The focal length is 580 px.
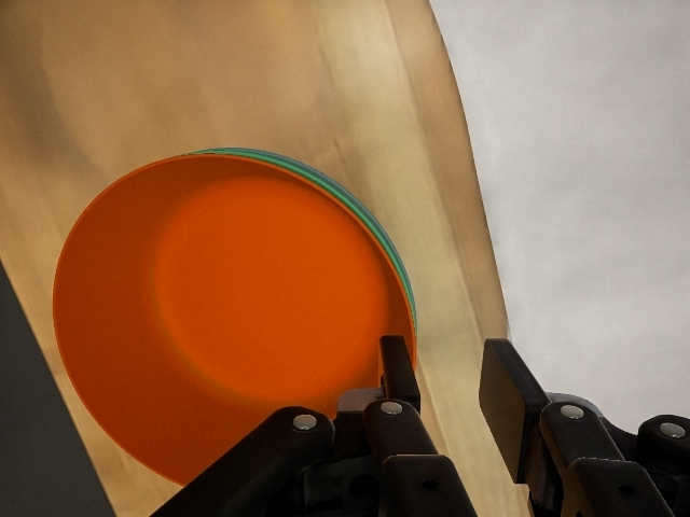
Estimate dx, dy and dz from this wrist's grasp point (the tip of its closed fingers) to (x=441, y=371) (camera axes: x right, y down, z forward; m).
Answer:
(0.013, 0.015, 0.075)

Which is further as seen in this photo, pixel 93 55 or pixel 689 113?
pixel 93 55

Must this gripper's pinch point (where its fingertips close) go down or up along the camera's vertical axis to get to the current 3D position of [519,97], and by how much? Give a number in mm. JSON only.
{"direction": "up", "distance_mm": 90}

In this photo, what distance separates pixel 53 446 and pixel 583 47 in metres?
1.75

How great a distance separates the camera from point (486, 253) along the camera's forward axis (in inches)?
8.87

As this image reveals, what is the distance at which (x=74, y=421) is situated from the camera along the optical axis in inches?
11.22

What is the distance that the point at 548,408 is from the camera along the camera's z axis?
123mm

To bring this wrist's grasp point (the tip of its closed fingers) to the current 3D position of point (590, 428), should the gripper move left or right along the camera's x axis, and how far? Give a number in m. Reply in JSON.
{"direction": "right", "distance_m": 0.021}

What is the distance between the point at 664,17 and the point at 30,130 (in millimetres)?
249

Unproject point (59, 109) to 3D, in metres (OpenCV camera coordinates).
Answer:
(-0.120, -0.063, 0.242)

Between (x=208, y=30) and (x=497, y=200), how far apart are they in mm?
128

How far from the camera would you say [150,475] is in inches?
11.24

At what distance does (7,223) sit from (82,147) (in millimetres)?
55

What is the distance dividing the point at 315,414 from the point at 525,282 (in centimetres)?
13.2

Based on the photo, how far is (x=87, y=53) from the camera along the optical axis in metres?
0.23

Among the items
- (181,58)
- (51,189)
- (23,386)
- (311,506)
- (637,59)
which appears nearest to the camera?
(311,506)

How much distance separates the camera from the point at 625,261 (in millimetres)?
214

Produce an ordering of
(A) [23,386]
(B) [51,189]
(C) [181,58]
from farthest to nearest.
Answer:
(A) [23,386]
(B) [51,189]
(C) [181,58]

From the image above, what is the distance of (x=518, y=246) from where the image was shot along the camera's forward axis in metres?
0.22

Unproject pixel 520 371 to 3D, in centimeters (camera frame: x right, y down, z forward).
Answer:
(4.4, 2.8, 14.4)

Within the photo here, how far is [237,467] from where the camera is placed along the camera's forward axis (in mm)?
101

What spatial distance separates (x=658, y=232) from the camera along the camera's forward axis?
0.21 meters

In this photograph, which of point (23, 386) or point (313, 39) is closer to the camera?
point (313, 39)

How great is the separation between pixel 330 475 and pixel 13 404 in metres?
1.76

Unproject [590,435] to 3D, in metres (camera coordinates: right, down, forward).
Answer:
(0.048, 0.035, 0.113)

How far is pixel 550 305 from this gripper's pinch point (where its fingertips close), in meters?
0.08
